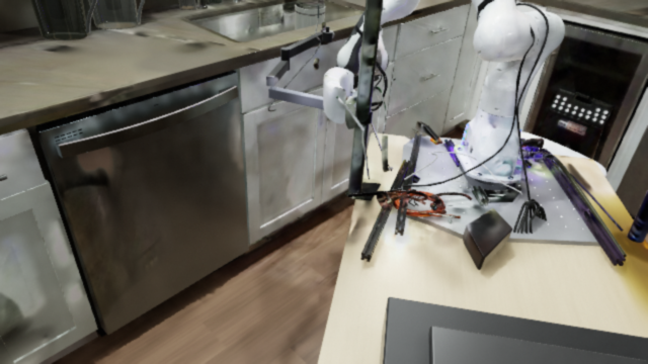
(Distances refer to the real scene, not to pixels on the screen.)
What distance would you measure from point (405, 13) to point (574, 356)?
1.07 metres

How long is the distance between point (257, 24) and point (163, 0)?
395 mm

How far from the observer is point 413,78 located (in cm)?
230.9

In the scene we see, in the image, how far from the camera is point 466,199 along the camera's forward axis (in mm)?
1213

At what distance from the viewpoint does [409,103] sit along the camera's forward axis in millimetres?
2386

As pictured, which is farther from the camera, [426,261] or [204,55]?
[204,55]

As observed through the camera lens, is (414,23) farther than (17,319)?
Yes

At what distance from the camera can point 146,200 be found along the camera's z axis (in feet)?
4.83

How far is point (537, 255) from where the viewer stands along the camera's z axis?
3.497ft

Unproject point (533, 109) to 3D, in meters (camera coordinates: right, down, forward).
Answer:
(1.155, -0.400, 2.624)

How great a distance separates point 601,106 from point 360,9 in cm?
132.2

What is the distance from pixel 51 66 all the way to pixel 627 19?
238.2 cm

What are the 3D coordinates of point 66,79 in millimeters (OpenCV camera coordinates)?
(-692, -276, 1275)

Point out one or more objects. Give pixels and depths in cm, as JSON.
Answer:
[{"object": "drawer", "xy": [449, 29], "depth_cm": 228.4}, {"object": "black block", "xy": [496, 233], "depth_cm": 104.0}, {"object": "cabinet door", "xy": [271, 147], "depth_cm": 180.6}]

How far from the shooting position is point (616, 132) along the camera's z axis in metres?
2.41

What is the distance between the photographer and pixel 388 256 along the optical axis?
103.9cm

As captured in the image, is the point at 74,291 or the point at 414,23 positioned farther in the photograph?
the point at 414,23

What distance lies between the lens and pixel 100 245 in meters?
1.42
